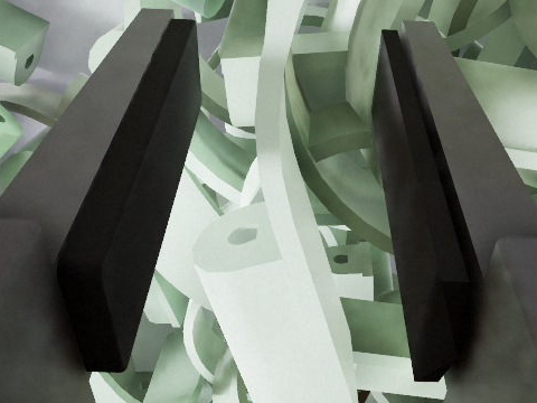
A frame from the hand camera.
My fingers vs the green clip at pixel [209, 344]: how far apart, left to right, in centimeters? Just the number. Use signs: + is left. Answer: 3.3
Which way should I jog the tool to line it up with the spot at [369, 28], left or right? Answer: right
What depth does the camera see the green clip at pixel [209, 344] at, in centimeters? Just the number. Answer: 21.6
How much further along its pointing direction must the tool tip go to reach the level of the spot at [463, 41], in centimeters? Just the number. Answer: 3.5
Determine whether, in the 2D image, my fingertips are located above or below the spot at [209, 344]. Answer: above
